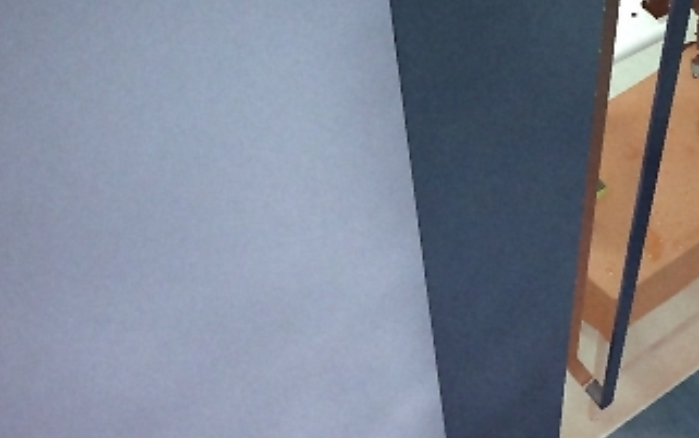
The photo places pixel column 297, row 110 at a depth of 34.1 in.
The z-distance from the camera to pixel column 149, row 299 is 37.3 in.
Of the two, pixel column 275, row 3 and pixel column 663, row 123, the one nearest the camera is pixel column 275, row 3.
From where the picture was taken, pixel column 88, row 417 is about 40.6 in away.
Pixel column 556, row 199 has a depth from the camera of 49.5 in.
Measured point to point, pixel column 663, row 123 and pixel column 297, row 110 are 24.6 in apart.
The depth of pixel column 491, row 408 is 65.3 in.
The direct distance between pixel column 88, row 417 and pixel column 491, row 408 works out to 33.9 in.
